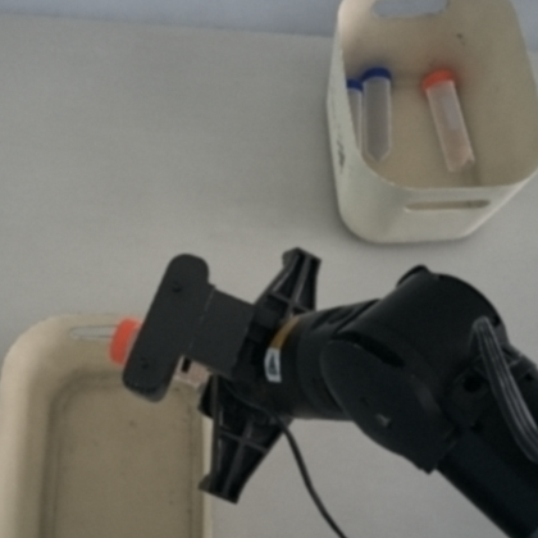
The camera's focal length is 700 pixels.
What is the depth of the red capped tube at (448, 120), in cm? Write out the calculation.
Physical size ≈ 10.5 cm
Opposite edges: (438, 82), (463, 170)
Apparent size = √((463 − 438)² + (170 − 82)²) = 91 px
Depth = focal length × physical size ÷ apparent size = 700 × 10.5 ÷ 91 = 80.8 cm
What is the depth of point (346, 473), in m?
0.678
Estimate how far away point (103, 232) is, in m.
0.786
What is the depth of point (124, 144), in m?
0.827
